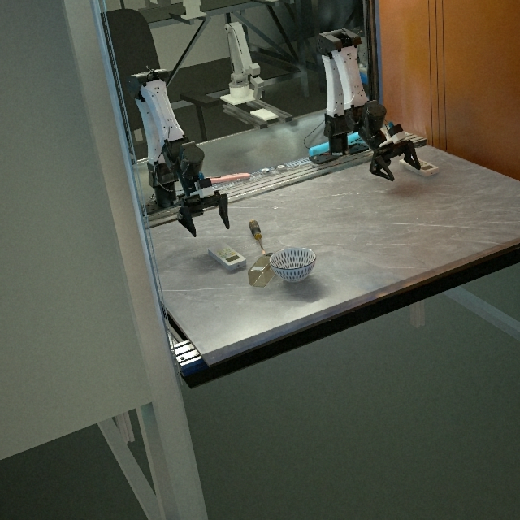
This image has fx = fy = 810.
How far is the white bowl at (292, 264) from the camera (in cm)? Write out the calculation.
Physical size ≈ 10.4 cm
Opposite edges: (270, 264), (314, 264)
Apparent size = 314 − 270 = 44 px
Depth = focal length × physical size ÷ apparent size = 810 × 10.4 ÷ 44 = 191.5 cm
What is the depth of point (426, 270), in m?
1.949
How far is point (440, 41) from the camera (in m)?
2.534
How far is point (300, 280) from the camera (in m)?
1.967
